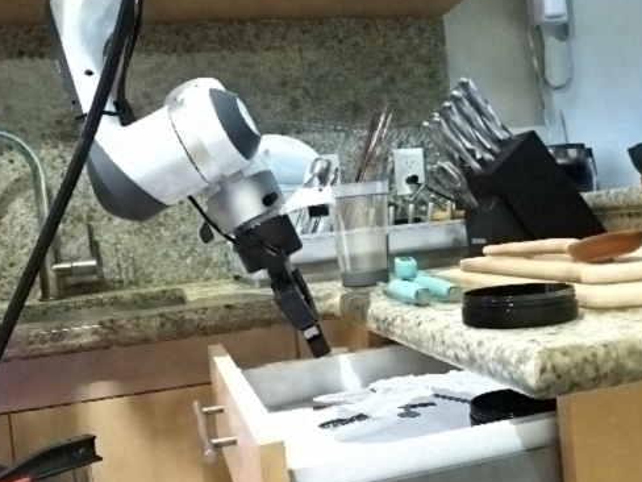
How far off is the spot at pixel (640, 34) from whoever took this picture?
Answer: Approximately 6.2 ft.
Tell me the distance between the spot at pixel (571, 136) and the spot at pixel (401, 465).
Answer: Approximately 4.9 ft.
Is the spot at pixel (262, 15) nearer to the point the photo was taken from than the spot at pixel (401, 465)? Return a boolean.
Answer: False
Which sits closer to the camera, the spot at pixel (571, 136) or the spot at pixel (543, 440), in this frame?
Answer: The spot at pixel (543, 440).
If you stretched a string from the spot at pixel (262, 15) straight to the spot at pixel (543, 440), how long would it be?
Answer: Approximately 4.2 ft.
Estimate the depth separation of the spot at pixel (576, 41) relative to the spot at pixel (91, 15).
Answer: Approximately 3.6 ft.
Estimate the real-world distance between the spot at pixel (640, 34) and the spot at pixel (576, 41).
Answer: Approximately 0.6 ft.
